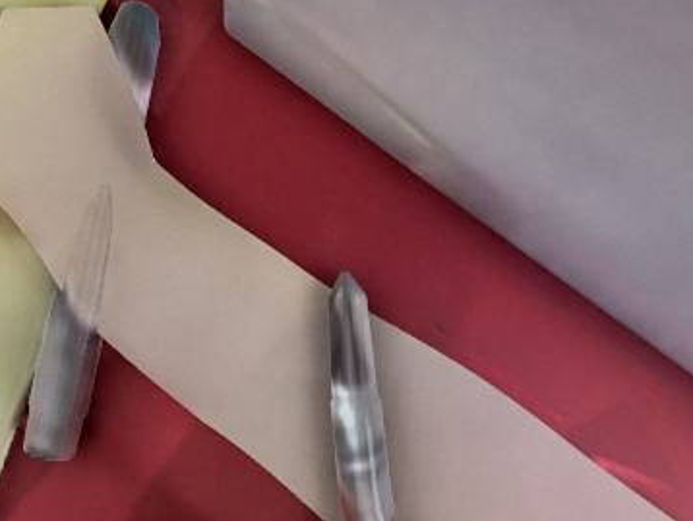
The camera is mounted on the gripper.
what is distance of point column 150, row 173 to the camera
a. 4.5 inches
b. 2.4 inches
c. 0.7 inches
d. 1.3 inches
a. 4.5 inches
I'd like the distance from the camera to the beige paper strip seen at column 179, row 252.
a. 3.3 inches
b. 4.7 inches
c. 6.5 inches
d. 9.2 inches
b. 4.7 inches
Estimate the distance that separates point column 153, row 310 and the beige paper strip seen at column 179, row 252.
0.6 inches
Need depth of point column 130, row 152 from the camera.
a. 2.5 inches
b. 4.4 inches
b. 4.4 inches
How far is point column 157, row 316 from me, looking through this camera?
a. 24.8 inches
b. 14.1 inches
c. 8.0 inches
d. 4.6 inches
d. 4.6 inches
Need depth of point column 115, row 320 from the camera.
a. 1.2 inches
b. 2.3 inches
c. 4.4 inches
c. 4.4 inches
Is the camera more than 2 inches away from point column 62, row 326?
a. Yes
b. No
a. Yes
How far would I have to move to get from point column 62, row 326 to point column 130, row 152 in a straight line?
a. 1.7 inches
b. 3.2 inches
a. 1.7 inches
